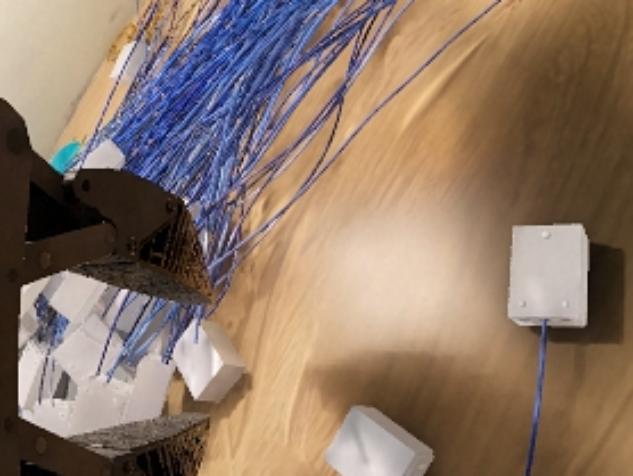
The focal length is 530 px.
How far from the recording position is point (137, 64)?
406 mm

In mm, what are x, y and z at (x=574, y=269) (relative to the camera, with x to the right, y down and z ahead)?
(84, 9, 159)

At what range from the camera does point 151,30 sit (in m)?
0.428

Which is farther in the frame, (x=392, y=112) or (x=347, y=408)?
(x=392, y=112)

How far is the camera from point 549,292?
0.161 metres

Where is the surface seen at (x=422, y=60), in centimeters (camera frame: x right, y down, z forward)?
(4.9, -8.7, 24.6)

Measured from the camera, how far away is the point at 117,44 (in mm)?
470

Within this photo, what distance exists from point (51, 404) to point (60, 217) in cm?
17.1

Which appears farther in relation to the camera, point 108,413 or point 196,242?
point 108,413

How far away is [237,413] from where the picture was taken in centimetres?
24.4

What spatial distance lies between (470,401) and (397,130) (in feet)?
0.411

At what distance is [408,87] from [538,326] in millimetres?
129

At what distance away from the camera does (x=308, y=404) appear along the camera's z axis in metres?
0.222

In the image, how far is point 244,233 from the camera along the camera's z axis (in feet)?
0.909

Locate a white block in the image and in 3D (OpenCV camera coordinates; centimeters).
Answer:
(222,370), at (-4.4, 5.9, 23.7)

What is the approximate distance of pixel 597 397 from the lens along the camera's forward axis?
15.5cm

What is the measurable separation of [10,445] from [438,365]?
156 mm

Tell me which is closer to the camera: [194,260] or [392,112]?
[194,260]
